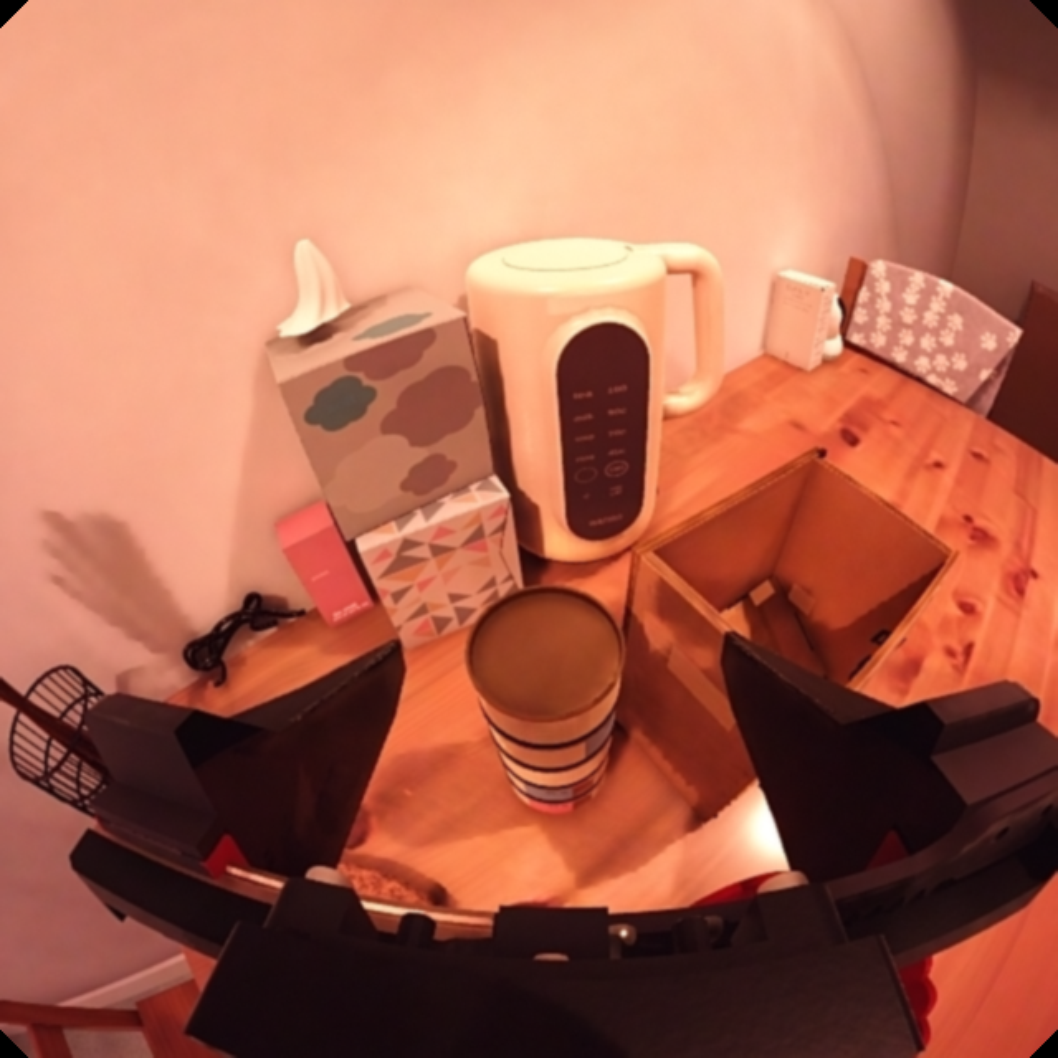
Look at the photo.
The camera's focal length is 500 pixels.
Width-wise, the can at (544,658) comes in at 2.6 inches.
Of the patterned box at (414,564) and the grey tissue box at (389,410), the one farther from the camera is the patterned box.
